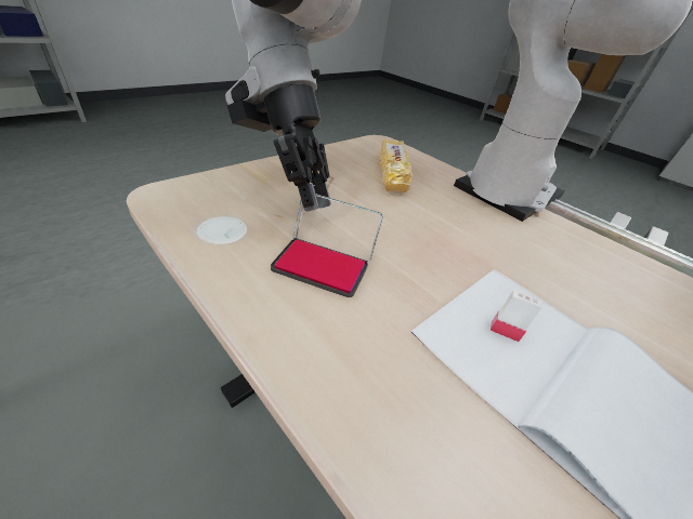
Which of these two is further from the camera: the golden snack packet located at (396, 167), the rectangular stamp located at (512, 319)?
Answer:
It would be the golden snack packet.
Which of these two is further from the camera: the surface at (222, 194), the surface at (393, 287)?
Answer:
It would be the surface at (222, 194).
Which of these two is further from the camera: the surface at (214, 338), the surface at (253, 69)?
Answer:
It would be the surface at (214, 338).
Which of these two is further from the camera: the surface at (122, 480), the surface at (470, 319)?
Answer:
It would be the surface at (122, 480).
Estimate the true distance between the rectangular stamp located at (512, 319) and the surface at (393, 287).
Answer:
Close to 159mm.
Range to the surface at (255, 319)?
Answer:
Approximately 407mm.
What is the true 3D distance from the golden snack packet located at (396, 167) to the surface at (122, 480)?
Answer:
Best guess: 1025mm.
